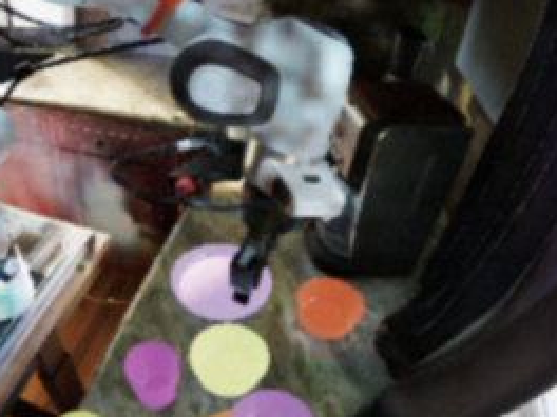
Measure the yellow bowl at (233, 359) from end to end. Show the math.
Physical size: about 11.6 cm
Edges: (202, 331), (255, 384)
Apparent size = sqrt((255 - 202)^2 + (384 - 331)^2) = 75 px
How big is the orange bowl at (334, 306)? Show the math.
Physical size: about 11.8 cm
Edges: (297, 308), (362, 308)
Apparent size = 362 - 297 = 65 px
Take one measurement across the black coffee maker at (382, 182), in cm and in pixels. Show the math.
Physical size: about 40.1 cm
Edges: (345, 277), (421, 84)
Apparent size = sqrt((421 - 345)^2 + (277 - 84)^2) = 207 px
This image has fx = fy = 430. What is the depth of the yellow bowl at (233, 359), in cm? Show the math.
Distance from the camera = focal length * physical size / apparent size = 430 * 11.6 / 75 = 66.5 cm
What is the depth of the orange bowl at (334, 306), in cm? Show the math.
Distance from the camera = focal length * physical size / apparent size = 430 * 11.8 / 65 = 78.1 cm
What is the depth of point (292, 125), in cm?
40.8
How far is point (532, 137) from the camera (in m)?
0.561
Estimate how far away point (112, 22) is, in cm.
43.1
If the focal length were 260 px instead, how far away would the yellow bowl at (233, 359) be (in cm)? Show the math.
Distance from the camera = focal length * physical size / apparent size = 260 * 11.6 / 75 = 40.2 cm
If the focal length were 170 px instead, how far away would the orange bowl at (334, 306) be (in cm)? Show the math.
Distance from the camera = focal length * physical size / apparent size = 170 * 11.8 / 65 = 30.9 cm
